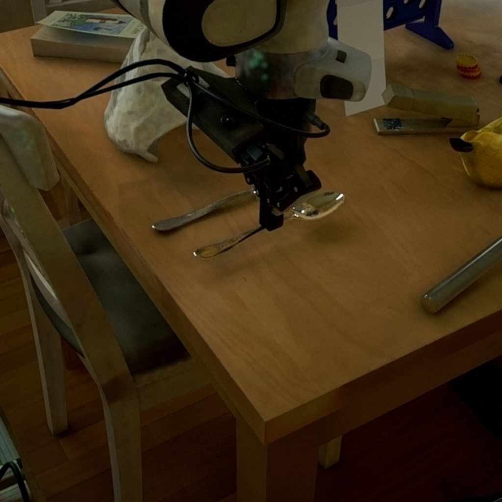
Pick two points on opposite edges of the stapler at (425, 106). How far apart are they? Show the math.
Real size ≈ 5.8 cm
Edges: (425, 90), (427, 134)
Size in the image = √((427 − 425)² + (134 − 90)²) = 44 px
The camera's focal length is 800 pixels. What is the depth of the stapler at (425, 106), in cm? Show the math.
Distance from the camera = focal length × real size ÷ size in the image = 800 × 5.8 ÷ 44 = 105.5 cm
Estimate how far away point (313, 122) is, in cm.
74.3
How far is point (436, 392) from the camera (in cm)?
168.9
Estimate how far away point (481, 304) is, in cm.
82.7
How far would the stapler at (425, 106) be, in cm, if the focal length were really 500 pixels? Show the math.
Distance from the camera = focal length × real size ÷ size in the image = 500 × 5.8 ÷ 44 = 65.9 cm
